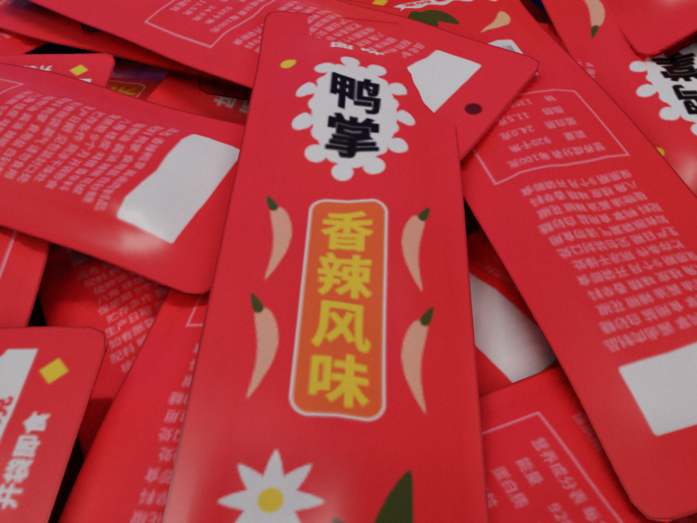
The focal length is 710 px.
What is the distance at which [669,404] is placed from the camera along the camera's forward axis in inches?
6.56

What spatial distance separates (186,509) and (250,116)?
12.5 cm

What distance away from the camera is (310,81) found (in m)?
0.226

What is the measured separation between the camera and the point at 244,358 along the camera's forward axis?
16.5 centimetres

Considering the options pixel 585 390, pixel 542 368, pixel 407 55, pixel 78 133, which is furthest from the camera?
pixel 407 55

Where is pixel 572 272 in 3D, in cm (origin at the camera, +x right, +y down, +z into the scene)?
(6.0, 0.3, 19.1)

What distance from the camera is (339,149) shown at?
211mm

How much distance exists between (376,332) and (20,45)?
0.760 ft

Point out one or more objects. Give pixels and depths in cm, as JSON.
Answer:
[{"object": "red packet", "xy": [326, 293], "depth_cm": 17.8}]

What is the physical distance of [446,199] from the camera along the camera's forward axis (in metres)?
0.206

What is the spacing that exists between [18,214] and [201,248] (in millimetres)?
57

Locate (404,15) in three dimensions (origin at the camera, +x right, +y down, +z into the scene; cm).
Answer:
(2.2, -9.7, 28.1)

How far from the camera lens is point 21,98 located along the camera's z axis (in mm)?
237

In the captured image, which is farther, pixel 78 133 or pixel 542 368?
pixel 78 133

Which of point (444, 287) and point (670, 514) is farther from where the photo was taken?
point (444, 287)

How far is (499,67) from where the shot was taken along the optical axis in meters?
0.247

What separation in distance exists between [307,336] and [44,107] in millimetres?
129

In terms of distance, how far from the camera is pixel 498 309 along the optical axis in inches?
8.38
